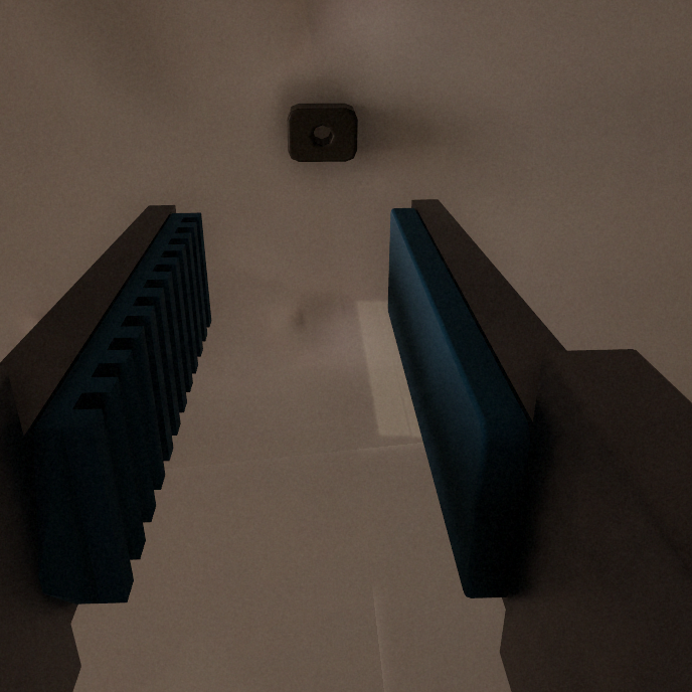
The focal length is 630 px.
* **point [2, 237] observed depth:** 121 millimeters
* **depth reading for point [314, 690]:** 197 millimeters
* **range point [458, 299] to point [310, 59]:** 71 millimeters
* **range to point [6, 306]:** 129 millimeters
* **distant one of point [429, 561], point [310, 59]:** point [429, 561]
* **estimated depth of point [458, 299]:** 58 millimeters
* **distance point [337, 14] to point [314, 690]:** 183 millimeters
